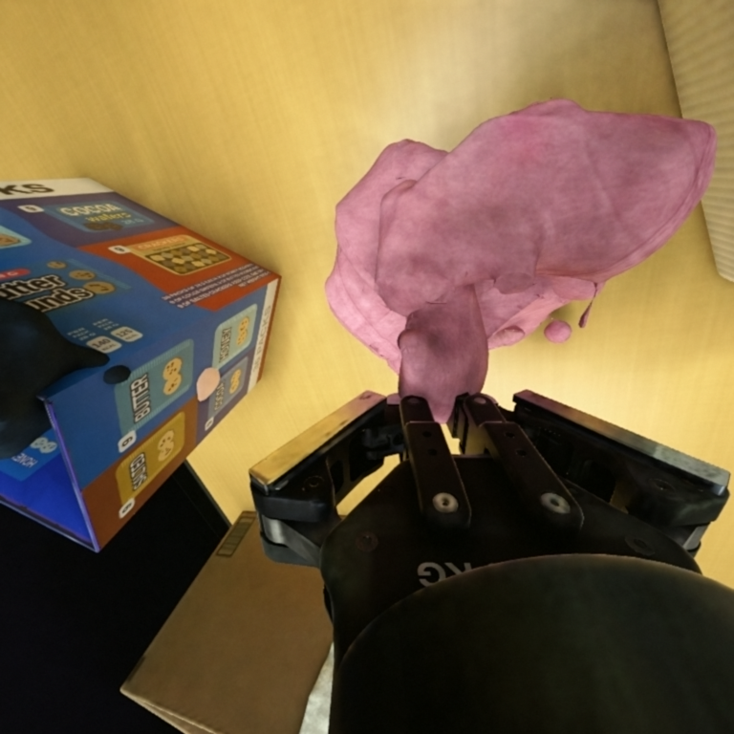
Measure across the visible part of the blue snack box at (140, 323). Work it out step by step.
Real size ≈ 29.2 cm
Endpoints: (140, 204), (140, 506)
Size in pixels = 506 − 204 = 302 px
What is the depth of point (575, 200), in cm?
11.1
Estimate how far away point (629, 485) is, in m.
0.087
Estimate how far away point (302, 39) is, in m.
0.228
